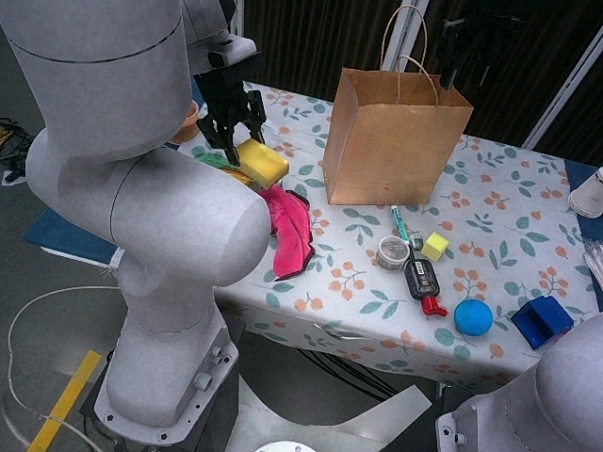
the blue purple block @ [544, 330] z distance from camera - 792mm
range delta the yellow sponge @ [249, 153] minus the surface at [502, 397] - 248mm
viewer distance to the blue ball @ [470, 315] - 743mm
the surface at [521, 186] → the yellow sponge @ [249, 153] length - 634mm
